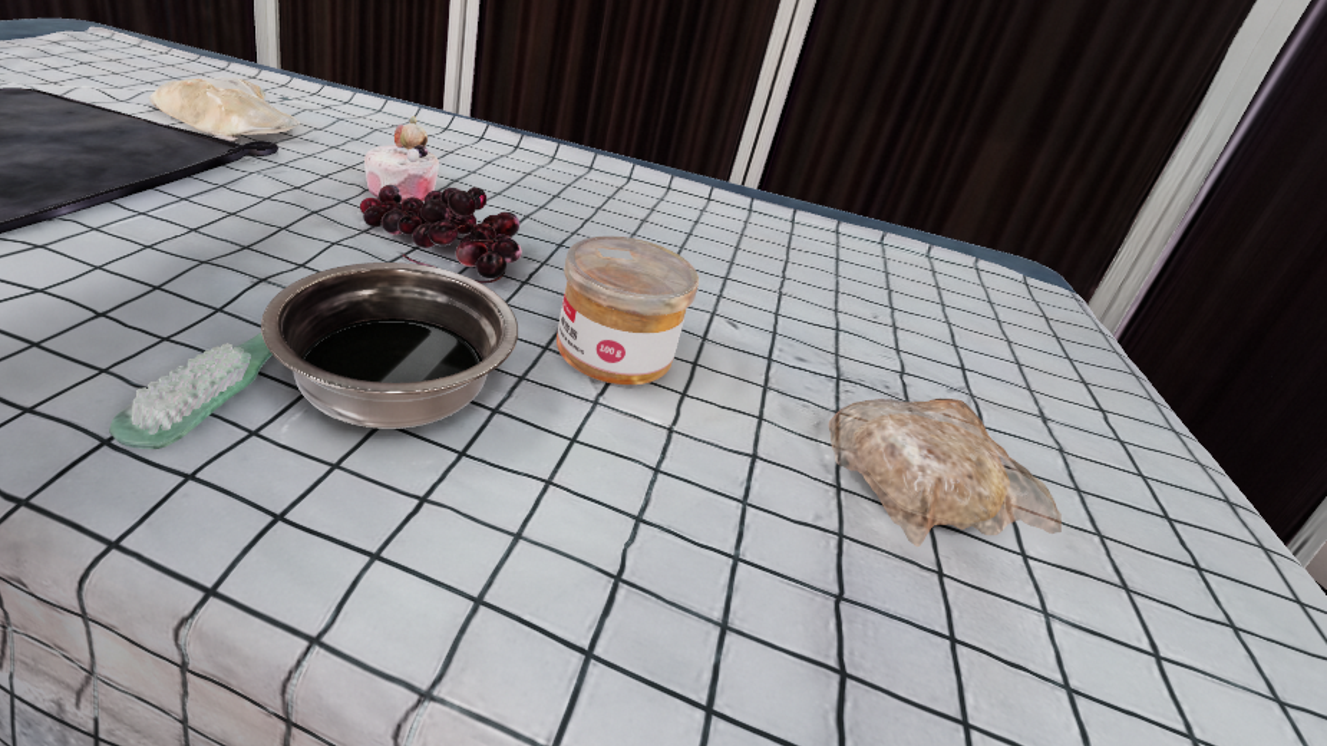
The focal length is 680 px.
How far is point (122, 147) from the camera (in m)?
0.604
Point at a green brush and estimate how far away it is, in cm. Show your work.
Position in the image: (213, 370)
Edge pixels: (177, 368), (206, 418)
Apparent size = √((206 − 177)² + (418 − 368)²) = 58 px
Real size ≈ 3.0 cm
Depth = focal length × real size / apparent size = 680 × 3.0 / 58 = 35.2 cm
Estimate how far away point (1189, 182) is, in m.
0.860
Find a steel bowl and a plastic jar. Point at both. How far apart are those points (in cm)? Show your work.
Steel bowl: pixel (398, 343), depth ≈ 40.8 cm
Plastic jar: pixel (629, 340), depth ≈ 40.8 cm
Offset across the image ≈ 13.9 cm
Depth offset = 40.8 − 40.8 = 0.0 cm
Total distance = √(offset across the image² + depth offset²) = √(13.9² + 0.0²) = 13.9 cm
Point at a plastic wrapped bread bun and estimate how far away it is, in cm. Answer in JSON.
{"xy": [914, 439], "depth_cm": 36.8}
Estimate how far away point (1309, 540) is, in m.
1.092
